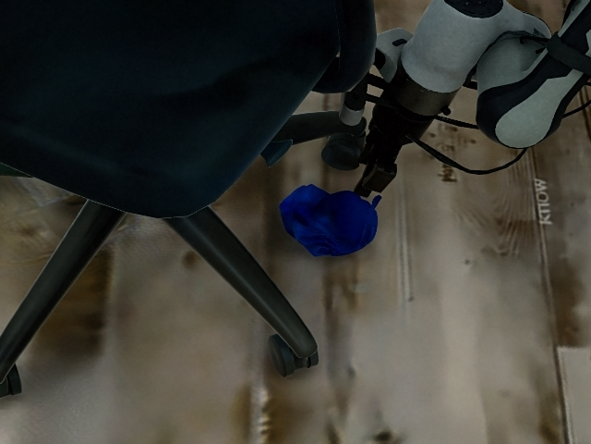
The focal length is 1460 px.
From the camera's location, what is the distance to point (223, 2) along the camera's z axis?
1.687 m

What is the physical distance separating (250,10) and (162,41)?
0.114 metres

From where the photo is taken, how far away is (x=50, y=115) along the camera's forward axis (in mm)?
1559

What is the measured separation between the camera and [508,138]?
1.740 meters

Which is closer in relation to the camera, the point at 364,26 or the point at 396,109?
the point at 364,26

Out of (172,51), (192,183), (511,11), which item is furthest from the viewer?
(511,11)

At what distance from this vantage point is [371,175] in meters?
1.903

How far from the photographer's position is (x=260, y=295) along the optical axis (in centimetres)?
186.7

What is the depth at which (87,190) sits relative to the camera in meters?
1.547

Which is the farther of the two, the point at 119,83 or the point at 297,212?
the point at 297,212

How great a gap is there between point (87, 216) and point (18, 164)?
0.331 metres

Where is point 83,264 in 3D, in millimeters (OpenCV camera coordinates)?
(-273, 54, 1884)

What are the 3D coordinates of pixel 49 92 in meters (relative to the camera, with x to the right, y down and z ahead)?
(-0.266, -0.140, 1.580)

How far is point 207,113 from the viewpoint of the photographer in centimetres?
156.8

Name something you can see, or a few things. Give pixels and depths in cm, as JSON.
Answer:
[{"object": "blue cloth", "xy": [323, 221], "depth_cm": 204.5}]

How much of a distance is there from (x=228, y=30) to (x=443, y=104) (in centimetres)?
32.6

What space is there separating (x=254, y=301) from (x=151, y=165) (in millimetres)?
396

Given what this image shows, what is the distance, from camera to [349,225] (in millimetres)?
2027
